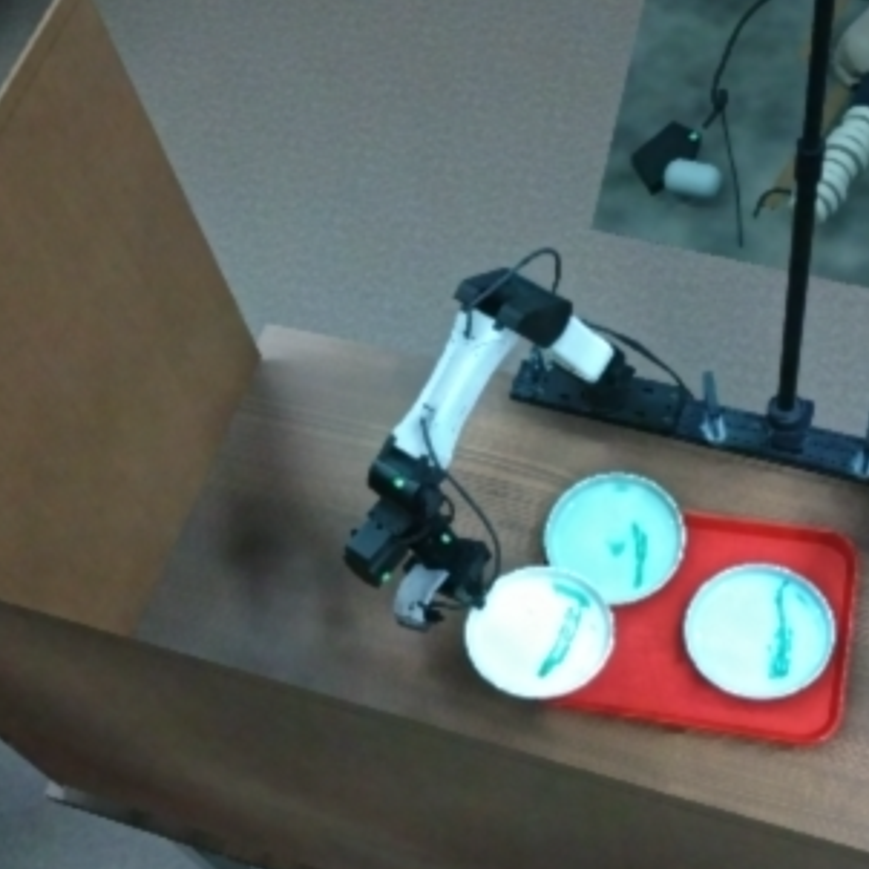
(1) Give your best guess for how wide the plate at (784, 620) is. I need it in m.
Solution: 0.18
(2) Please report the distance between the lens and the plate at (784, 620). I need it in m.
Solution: 1.89
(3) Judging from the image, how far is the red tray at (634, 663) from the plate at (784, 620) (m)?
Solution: 0.20
